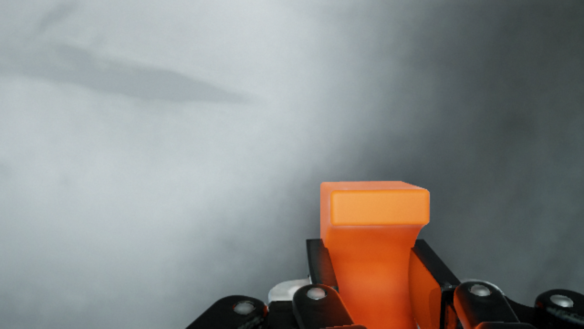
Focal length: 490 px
Range to point (x=150, y=227), in cm? Number only.
Answer: 22.5
Quick one: depth of point (x=335, y=202), in cm? Number only.
Answer: 14.3
What distance separates point (x=245, y=175) from point (x=335, y=202), in cm? Number only.
Answer: 9.0
What depth would a depth sensor at the camera report for point (x=271, y=138), in cm? Number only.
Answer: 22.6
Estimate how far point (x=54, y=47) lies from point (x=86, y=162) in the physical scene. Use cm. Number only.
Answer: 5.2
How far is point (x=205, y=151) away from point (x=271, y=138), in cm? Number only.
Answer: 3.1
does the camera sit more than 12 cm from point (x=205, y=151)
Answer: yes
